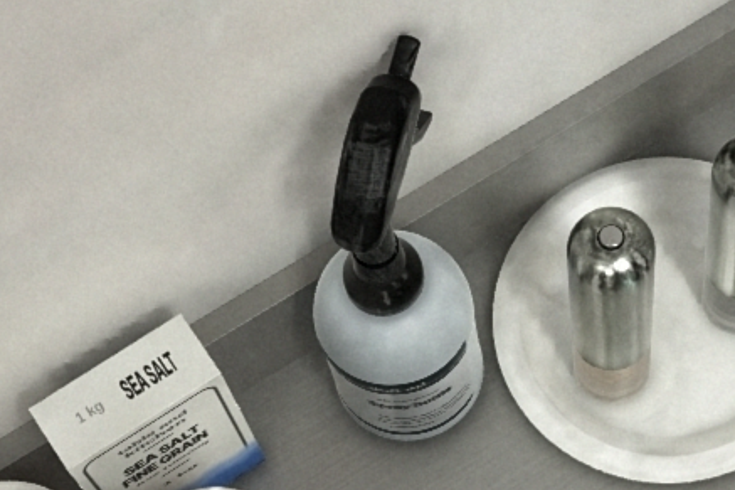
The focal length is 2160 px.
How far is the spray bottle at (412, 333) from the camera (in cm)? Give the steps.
Physical size: about 9.2 cm
Edge pixels: (328, 363), (474, 312)
Size in the image = sqrt((474 - 328)^2 + (363 - 312)^2) = 155 px
Distance = focal length * physical size / size in the image = 2160 * 9.2 / 155 = 128.2 cm
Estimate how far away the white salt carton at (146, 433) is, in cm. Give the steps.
Physical size: about 10.2 cm
Edge pixels: (75, 479), (226, 384)
Size in the image = sqrt((226 - 75)^2 + (479 - 384)^2) = 178 px
Distance = focal length * physical size / size in the image = 2160 * 10.2 / 178 = 123.8 cm
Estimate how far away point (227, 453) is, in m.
1.340
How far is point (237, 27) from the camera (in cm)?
106.2
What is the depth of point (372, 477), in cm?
138.4
